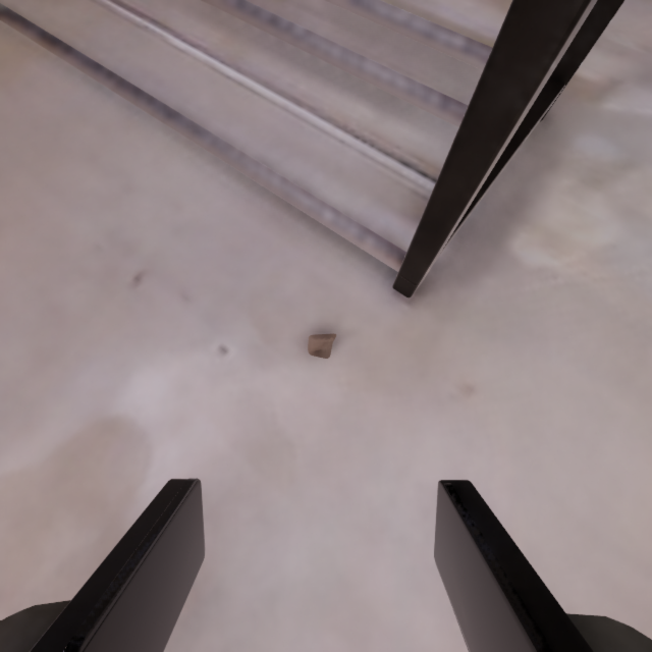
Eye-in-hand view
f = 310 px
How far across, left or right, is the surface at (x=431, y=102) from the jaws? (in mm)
73 mm right.
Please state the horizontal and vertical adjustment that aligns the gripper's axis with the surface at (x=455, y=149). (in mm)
41 mm right, 95 mm up.
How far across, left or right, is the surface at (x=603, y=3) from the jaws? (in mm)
151 mm right.
